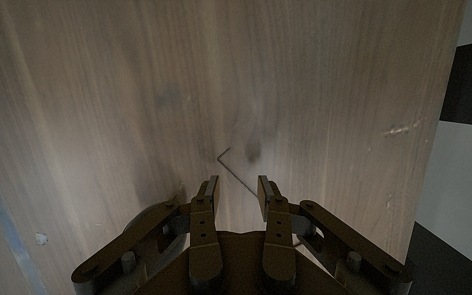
What tool-frame translation puts the tip on the spot at pixel (392,23) (cm)?
=> The hand-frame displacement from the fingertips to the spot at pixel (392,23) is 13.3 cm right, 13.8 cm up and 3.9 cm forward.
By how much should the gripper move forward to bring its tips level with the spot at pixel (151,46) (cm)?
=> Measured along the approach axis, the fingertips are short of the spot at pixel (151,46) by 3.8 cm.
Work out how far the gripper fingertips are from the spot at pixel (100,11). Give it in cm.
=> The gap between the jaw tips and the spot at pixel (100,11) is about 19.1 cm.
How far do the fingertips need to slide left or right to match up with the spot at pixel (151,46) (cm)?
=> The left-right offset of the spot at pixel (151,46) with respect to the end effector is 7.8 cm left.
